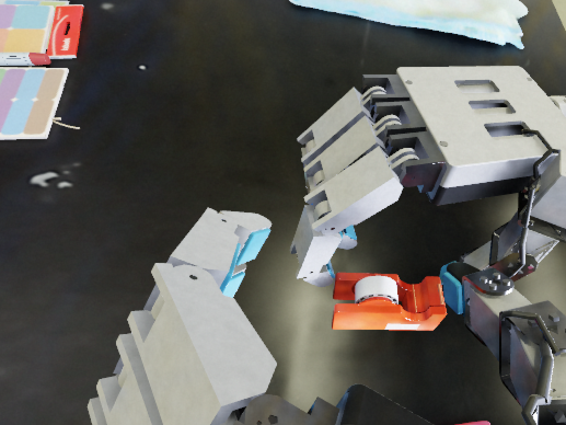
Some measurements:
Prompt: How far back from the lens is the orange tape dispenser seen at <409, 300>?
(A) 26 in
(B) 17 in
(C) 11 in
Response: C

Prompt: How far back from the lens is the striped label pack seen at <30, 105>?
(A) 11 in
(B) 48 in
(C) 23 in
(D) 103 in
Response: C

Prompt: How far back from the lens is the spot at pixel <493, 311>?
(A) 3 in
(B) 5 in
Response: B

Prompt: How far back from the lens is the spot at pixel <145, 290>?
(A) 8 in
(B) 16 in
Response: B

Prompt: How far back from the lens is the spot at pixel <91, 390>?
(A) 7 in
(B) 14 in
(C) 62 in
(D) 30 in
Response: B

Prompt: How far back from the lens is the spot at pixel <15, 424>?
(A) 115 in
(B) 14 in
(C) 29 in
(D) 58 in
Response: B

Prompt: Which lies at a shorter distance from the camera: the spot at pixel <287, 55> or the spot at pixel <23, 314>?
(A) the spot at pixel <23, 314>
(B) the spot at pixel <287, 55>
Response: A

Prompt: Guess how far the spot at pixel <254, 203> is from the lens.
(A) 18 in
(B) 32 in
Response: A

